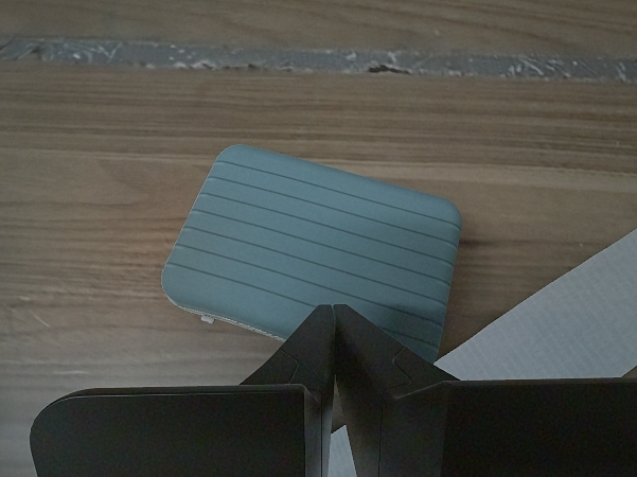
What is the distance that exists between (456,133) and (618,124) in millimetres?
98

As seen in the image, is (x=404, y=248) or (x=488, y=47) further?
(x=488, y=47)

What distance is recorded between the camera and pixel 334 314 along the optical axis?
0.105 metres

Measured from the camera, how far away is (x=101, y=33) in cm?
25.4

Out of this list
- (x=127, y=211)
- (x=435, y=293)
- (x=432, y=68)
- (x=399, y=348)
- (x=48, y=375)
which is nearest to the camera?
(x=399, y=348)

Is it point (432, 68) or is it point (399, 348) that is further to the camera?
point (432, 68)

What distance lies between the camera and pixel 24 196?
0.214 metres

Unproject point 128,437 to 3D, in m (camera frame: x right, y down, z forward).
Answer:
(-0.020, 0.021, 0.041)

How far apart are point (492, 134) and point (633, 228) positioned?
0.089 m

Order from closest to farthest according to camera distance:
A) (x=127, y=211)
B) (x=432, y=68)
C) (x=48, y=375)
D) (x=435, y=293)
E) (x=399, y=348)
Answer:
1. (x=399, y=348)
2. (x=435, y=293)
3. (x=48, y=375)
4. (x=127, y=211)
5. (x=432, y=68)

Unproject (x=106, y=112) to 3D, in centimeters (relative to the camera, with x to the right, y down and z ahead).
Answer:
(-12.9, -7.7, 23.3)

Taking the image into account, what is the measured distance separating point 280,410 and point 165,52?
268mm

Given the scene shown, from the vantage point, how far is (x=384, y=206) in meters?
0.164

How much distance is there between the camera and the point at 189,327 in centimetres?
19.0

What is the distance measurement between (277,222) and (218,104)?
0.114 meters

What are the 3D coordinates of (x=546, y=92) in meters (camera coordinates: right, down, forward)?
(0.141, -0.090, 0.238)

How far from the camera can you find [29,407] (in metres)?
0.178

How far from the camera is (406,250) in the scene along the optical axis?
15.8cm

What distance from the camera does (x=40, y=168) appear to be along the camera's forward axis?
0.220 meters

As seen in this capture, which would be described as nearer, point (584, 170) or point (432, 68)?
point (584, 170)

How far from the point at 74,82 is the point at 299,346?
0.250m

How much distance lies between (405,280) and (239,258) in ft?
0.221

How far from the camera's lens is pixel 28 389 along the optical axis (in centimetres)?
18.0
